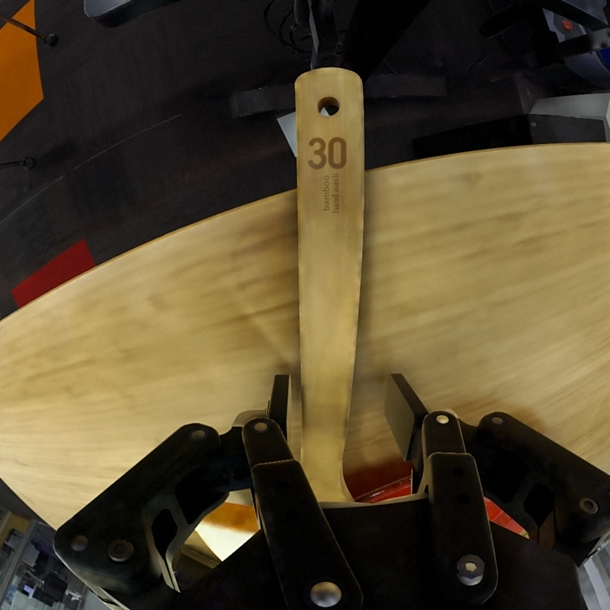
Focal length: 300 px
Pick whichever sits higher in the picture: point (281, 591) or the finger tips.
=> The finger tips.
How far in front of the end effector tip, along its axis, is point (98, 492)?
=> 2.7 cm.
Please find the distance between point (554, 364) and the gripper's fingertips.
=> 14.0 cm.
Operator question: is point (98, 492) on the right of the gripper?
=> No.
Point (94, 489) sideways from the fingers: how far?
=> Left: 20.1 cm.
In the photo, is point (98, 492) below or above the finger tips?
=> Below.
